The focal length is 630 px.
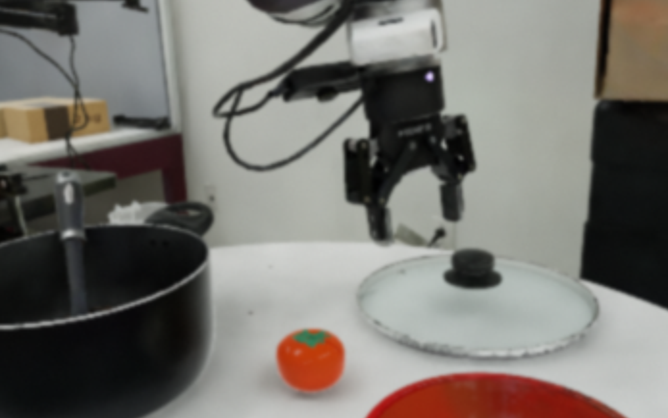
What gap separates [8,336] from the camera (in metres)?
0.431

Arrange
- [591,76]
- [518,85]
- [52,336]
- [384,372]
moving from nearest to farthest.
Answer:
[52,336] < [384,372] < [591,76] < [518,85]

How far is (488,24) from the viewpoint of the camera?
60.86 inches

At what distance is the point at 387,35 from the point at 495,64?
1.149 meters

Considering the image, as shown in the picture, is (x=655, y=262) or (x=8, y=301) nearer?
(x=8, y=301)

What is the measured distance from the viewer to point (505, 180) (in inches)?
63.80

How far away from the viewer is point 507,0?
4.938 feet

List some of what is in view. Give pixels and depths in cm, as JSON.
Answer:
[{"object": "black cooking pot", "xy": [156, 347], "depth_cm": 48.2}, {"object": "black ladle", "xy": [74, 218], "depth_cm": 63.7}, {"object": "clear glass lid", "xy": [486, 307], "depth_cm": 61.9}]

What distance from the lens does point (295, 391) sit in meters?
0.535

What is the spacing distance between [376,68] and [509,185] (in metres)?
1.137

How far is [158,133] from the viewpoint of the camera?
7.199 feet

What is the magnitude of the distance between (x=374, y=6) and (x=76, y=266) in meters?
0.367

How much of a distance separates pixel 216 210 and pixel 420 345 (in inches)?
70.81

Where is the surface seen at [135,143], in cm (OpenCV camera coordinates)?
(-68.3, -22.6, 212.0)

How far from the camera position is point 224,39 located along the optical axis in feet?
6.824

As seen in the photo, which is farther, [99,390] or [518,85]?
[518,85]

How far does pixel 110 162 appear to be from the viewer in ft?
6.725

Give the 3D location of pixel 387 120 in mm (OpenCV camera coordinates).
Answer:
(47, -79, 558)
